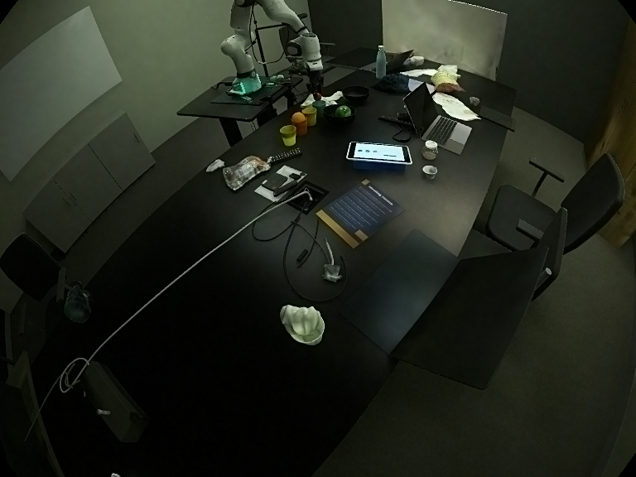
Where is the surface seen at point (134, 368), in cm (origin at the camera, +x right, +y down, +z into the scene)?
(-63.8, 45.1, 68.6)

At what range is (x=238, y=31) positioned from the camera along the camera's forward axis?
1.146 meters

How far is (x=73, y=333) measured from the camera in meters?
0.772

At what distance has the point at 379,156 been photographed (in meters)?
1.022

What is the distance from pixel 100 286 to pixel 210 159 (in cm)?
195.8

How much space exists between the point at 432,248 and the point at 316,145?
0.730 m

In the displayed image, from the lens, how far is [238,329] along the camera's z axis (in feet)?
2.453

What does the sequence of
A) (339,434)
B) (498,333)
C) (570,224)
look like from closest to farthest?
(498,333) → (339,434) → (570,224)

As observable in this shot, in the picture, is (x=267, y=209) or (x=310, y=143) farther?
(x=310, y=143)

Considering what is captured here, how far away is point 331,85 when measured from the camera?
1.627 meters

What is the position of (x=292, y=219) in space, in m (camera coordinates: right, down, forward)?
(-0.093, -0.072, 0.967)

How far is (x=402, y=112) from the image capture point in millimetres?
1328

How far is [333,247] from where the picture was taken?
0.875 m

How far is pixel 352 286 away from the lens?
78.7 cm

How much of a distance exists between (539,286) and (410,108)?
0.951 metres

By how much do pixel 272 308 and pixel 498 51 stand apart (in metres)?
2.411

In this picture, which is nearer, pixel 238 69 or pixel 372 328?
pixel 372 328

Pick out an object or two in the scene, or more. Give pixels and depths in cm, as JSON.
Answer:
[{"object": "empty black bowl", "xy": [362, 94], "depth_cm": 146.8}, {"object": "dark screen", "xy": [479, 322], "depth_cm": 49.1}, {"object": "open laptop", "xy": [439, 133], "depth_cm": 117.3}, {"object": "tablet", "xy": [365, 152], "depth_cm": 105.7}]
